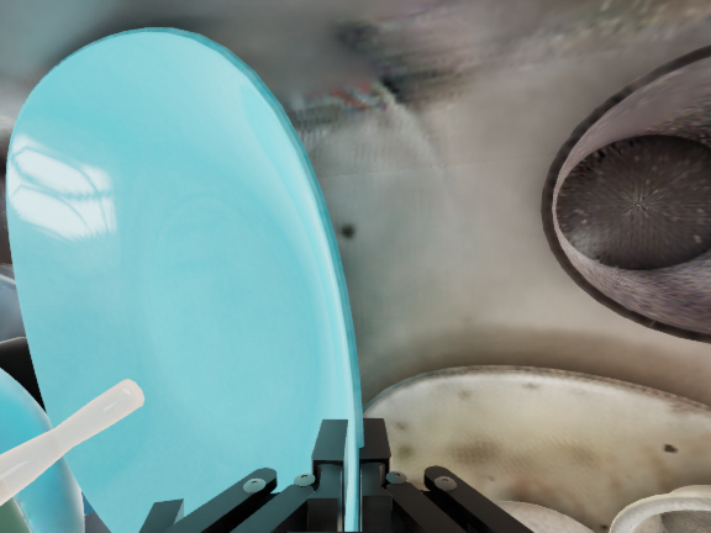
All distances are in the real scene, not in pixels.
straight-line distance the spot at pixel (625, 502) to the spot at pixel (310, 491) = 0.126 meters
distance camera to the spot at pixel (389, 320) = 0.159 meters
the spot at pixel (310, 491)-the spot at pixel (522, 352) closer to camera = the spot at pixel (310, 491)
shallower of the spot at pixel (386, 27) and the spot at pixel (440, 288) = the spot at pixel (386, 27)
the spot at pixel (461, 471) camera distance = 0.149 meters
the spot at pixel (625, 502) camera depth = 0.127 meters
